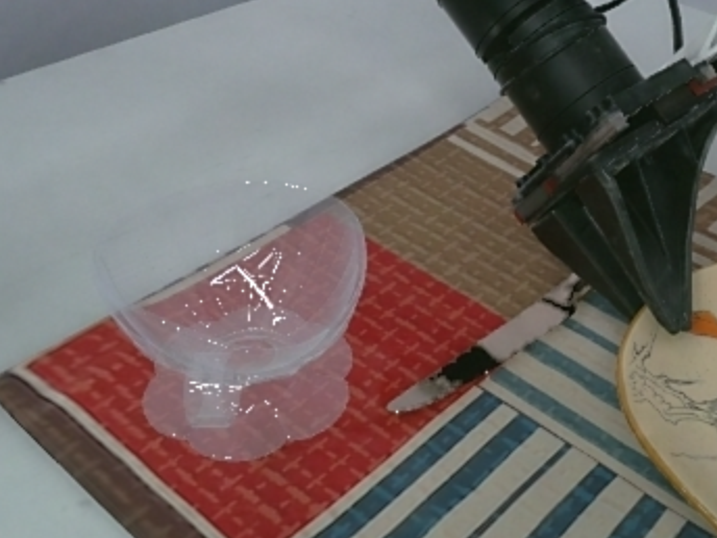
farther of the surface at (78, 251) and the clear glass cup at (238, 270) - The surface at (78, 251).
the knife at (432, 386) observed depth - 409 millimeters.
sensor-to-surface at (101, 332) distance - 452 millimeters.
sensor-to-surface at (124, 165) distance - 580 millimeters.
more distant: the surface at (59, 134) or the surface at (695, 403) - The surface at (59, 134).
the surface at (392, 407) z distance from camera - 399 millimeters.
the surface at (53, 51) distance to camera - 773 millimeters.
